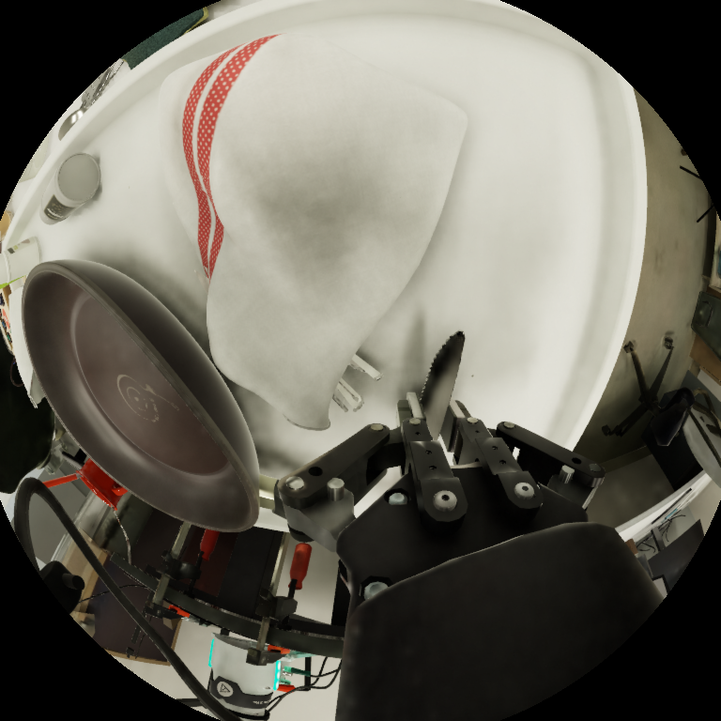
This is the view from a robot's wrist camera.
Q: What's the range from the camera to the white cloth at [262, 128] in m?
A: 0.052 meters
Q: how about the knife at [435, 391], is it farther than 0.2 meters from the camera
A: No
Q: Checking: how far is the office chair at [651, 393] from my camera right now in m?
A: 0.817 meters
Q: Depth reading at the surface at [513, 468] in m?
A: 0.076 meters
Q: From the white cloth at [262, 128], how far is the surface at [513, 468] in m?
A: 0.134 meters
